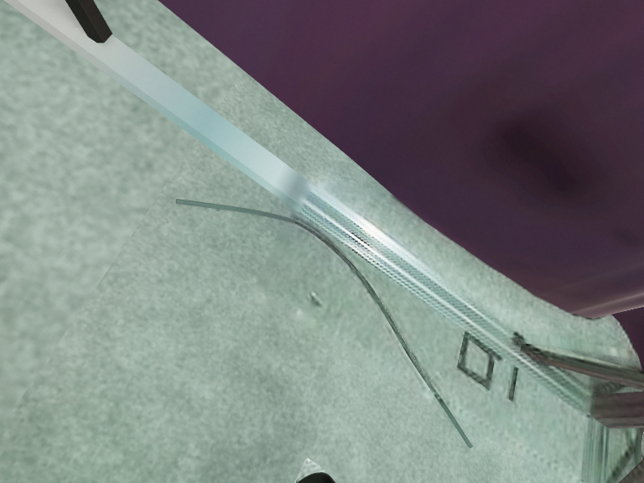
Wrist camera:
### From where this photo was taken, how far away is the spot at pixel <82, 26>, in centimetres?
118.4 cm

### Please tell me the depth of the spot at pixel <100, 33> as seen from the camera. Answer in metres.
1.190 m

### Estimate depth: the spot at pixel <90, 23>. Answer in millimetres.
1168 mm

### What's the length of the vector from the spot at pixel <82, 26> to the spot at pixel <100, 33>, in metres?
0.040 m

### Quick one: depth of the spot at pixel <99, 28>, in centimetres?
118.7 cm

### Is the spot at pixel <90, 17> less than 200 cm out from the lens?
yes

